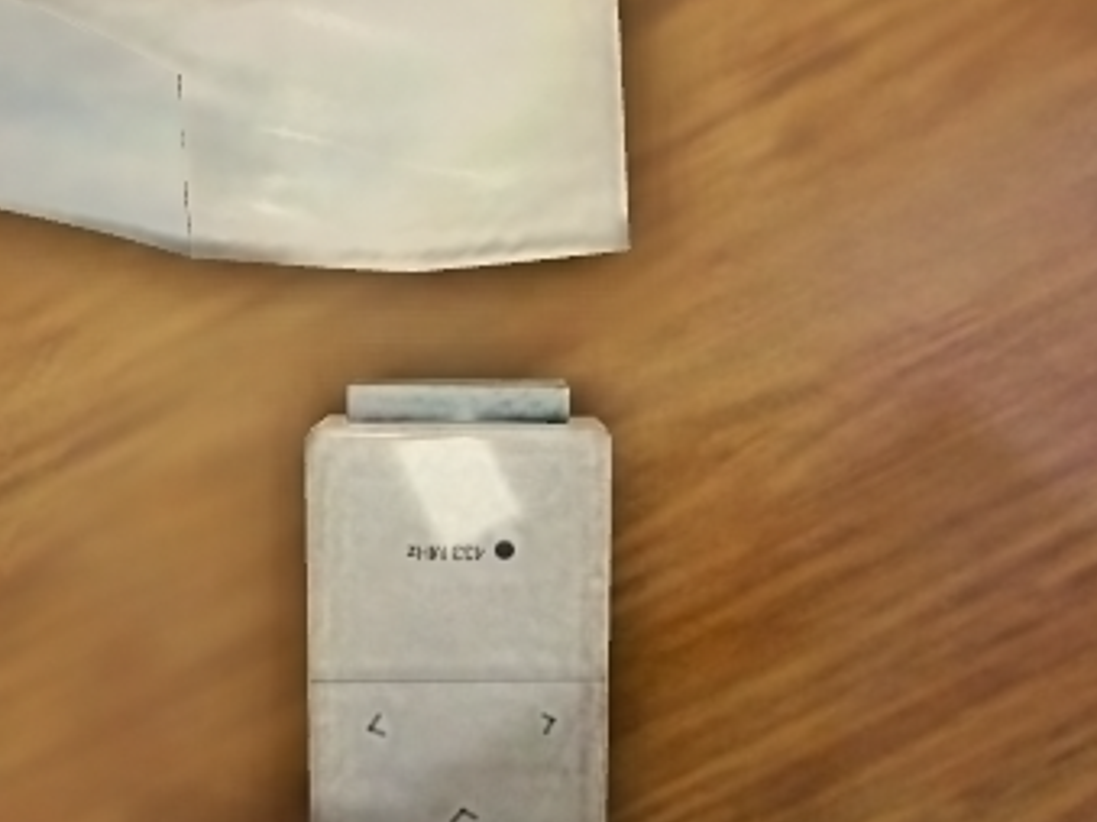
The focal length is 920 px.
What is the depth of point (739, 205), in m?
0.144
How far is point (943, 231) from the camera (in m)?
0.146
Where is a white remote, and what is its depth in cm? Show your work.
Position in the image: (480, 729)
Endpoints: (311, 779), (604, 779)
Apparent span = 604 - 311 = 293 px
True span ≈ 4.3 cm
Depth = focal length * true span / apparent span = 920 * 4.3 / 293 = 13.5 cm
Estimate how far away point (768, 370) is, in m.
0.147
